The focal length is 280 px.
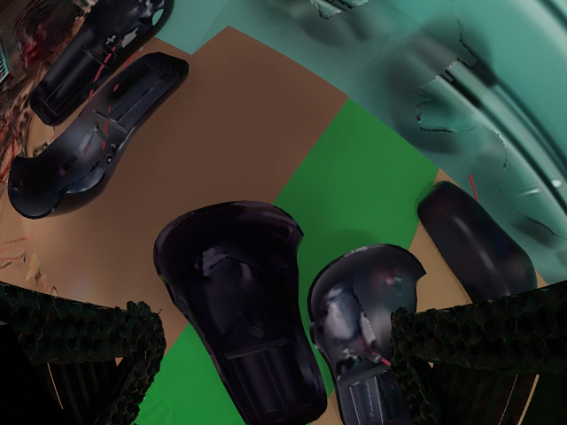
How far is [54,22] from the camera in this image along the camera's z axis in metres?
0.170

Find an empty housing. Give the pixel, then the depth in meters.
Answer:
(243, 258), 0.158 meters

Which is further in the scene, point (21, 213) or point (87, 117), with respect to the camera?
point (87, 117)

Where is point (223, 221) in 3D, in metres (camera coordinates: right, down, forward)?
(-0.030, 0.005, 0.138)

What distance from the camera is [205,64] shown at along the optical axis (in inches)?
7.43

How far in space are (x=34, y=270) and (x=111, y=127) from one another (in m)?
0.120

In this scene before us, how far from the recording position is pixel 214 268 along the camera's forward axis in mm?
157

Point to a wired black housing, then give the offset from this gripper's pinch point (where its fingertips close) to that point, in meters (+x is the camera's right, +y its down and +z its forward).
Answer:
(94, 44), offset (-0.153, -0.179, 0.082)

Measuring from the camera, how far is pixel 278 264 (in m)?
0.152

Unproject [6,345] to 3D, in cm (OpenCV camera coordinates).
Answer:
(-1.5, 0.7, 0.8)

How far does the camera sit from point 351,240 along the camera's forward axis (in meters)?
0.178

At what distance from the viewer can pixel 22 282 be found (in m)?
0.141

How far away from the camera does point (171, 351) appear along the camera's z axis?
0.151 metres

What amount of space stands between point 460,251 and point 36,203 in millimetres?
279

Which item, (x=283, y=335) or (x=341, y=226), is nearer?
(x=283, y=335)

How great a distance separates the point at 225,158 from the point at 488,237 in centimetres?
18.8

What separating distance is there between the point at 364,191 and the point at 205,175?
0.106m

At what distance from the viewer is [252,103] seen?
7.34 inches
